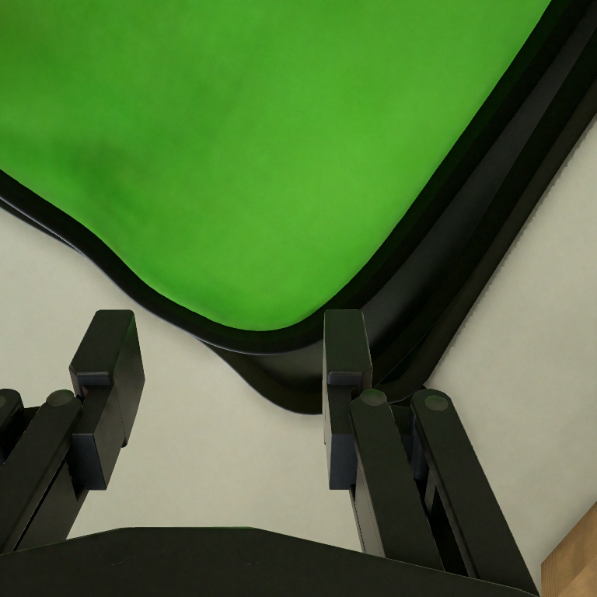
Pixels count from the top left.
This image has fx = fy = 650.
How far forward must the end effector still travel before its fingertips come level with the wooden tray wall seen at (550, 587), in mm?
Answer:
11 millimetres forward.
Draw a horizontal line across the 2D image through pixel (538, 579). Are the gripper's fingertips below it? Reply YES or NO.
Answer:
NO.
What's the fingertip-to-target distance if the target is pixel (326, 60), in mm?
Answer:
104 millimetres, roughly.
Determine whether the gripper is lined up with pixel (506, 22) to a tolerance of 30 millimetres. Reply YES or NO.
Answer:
NO
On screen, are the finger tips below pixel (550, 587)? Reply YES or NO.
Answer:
NO.
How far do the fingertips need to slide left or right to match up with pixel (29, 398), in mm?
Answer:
About 98 millimetres to the left, I think.
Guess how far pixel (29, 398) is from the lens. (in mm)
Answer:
Maybe 268 millimetres.
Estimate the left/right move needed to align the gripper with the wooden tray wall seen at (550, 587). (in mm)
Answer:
88 millimetres to the right or so.
